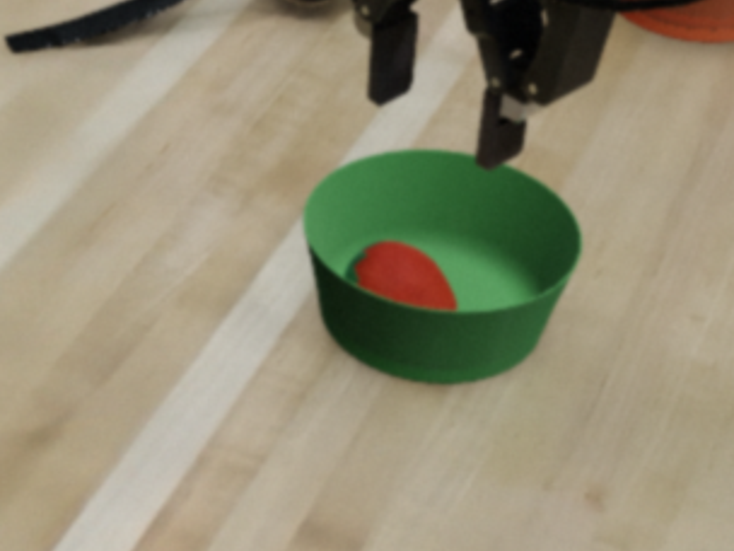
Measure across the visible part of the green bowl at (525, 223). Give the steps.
Real size ≈ 11.5 cm
Edge pixels: (312, 267), (577, 267)
Size in pixels = 577 - 312 = 265 px
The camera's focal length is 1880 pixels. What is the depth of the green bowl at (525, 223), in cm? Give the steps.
Distance = focal length * real size / size in pixels = 1880 * 11.5 / 265 = 81.6 cm
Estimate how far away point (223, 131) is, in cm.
95.5
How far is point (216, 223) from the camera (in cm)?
89.0
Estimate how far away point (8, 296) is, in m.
0.84
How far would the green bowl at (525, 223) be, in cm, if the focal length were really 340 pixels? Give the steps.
Distance = focal length * real size / size in pixels = 340 * 11.5 / 265 = 14.8 cm
